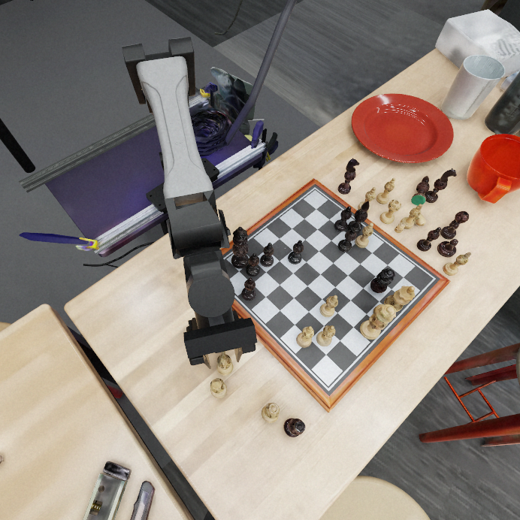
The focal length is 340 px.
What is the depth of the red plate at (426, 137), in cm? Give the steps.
True size ≈ 25.5 cm
Opposite edges: (351, 118), (452, 138)
Size in the image = √((452 - 351)² + (138 - 118)²) = 103 px
Depth = focal length × true size / size in the image = 340 × 25.5 / 103 = 84.2 cm
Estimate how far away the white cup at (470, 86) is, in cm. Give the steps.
True size ≈ 9.4 cm
Opposite edges: (456, 74), (485, 98)
Size in the image = √((485 - 456)² + (98 - 74)²) = 38 px
Depth = focal length × true size / size in the image = 340 × 9.4 / 38 = 84.1 cm
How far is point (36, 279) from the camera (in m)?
1.79
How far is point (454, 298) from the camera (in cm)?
68.4
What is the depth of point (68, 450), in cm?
56.9
